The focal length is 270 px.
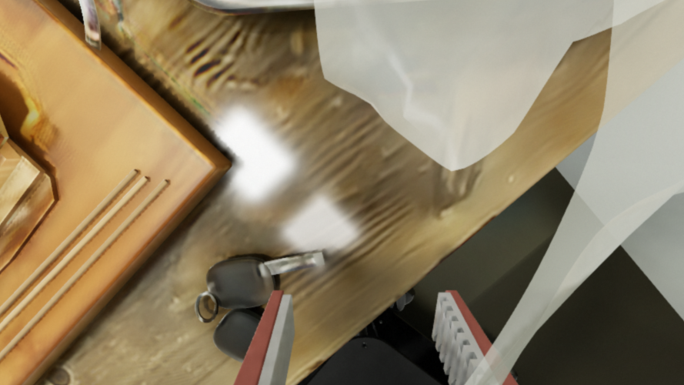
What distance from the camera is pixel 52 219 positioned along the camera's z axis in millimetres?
116

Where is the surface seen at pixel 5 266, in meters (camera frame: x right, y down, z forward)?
(-0.144, 0.031, 0.117)

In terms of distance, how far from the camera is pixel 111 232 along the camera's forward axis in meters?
0.117

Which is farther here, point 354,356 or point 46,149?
point 354,356

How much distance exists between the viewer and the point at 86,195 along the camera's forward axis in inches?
4.49

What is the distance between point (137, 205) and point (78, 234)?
2.8 centimetres

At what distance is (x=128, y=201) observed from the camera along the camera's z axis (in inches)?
4.51

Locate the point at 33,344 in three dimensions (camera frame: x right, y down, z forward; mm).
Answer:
(-140, 69, 125)

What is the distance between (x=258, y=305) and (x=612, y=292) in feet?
4.098

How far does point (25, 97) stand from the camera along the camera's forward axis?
4.24 inches

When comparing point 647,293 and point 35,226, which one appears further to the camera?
point 647,293

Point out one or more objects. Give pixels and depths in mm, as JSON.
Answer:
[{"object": "wooden cutting board", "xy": [50, 52], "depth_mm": 105}, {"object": "black keys", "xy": [236, 289], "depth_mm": 133}, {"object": "tan wooden skewer", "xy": [78, 246], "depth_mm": 115}]

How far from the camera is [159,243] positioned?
0.434 ft

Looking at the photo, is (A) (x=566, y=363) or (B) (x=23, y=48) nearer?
(B) (x=23, y=48)

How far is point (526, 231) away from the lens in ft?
2.889

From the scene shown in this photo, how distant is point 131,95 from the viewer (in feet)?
0.353

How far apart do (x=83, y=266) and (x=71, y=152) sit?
0.048 metres

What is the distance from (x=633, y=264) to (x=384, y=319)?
850 millimetres
